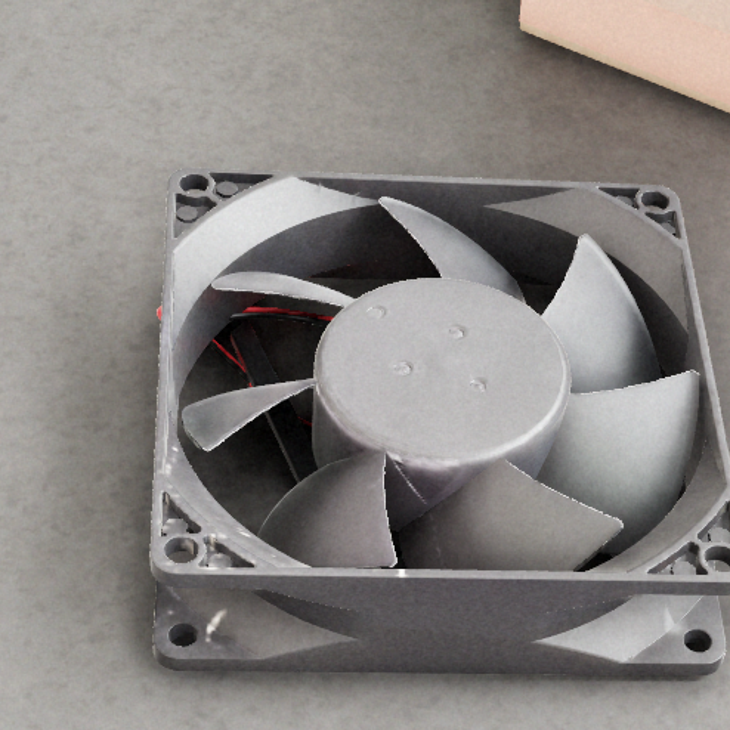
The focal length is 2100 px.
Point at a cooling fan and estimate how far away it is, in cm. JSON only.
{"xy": [571, 452], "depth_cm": 34.6}
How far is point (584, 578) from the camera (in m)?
0.318
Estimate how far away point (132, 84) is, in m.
0.426
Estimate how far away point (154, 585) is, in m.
0.342
